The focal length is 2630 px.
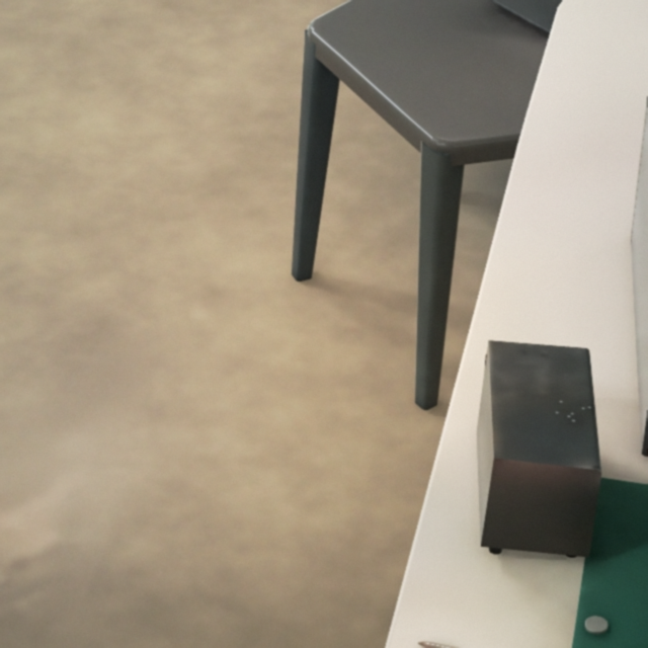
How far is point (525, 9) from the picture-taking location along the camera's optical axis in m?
3.625

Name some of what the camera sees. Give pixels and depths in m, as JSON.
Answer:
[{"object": "dark grey metallic box", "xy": [555, 456], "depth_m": 2.252}]

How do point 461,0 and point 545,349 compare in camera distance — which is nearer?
point 545,349

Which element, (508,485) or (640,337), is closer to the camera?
(508,485)

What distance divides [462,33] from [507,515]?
143.3 cm

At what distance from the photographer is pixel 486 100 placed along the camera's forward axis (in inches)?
136.96

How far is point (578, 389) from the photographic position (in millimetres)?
2332

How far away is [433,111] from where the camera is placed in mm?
3455

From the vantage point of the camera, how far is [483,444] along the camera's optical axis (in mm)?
2363

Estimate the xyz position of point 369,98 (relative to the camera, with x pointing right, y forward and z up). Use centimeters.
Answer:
(6.0, 351.9, 30.1)

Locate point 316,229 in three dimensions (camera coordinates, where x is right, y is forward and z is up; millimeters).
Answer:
(-11, 3827, 138)

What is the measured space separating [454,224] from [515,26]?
32.3 cm

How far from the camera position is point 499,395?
2.318 m

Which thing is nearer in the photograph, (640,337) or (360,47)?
(640,337)

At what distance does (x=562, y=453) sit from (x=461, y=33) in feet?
4.736

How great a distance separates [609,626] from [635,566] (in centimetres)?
8.0

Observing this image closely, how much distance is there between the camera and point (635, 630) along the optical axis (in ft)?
7.419

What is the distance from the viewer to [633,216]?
268.5cm
